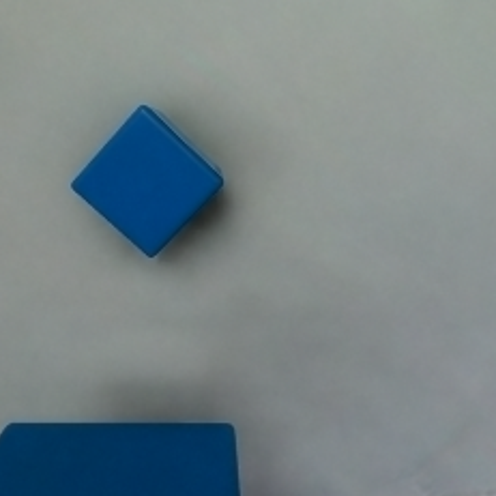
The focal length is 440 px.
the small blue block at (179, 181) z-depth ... 11 cm
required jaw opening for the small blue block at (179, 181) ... 3 cm
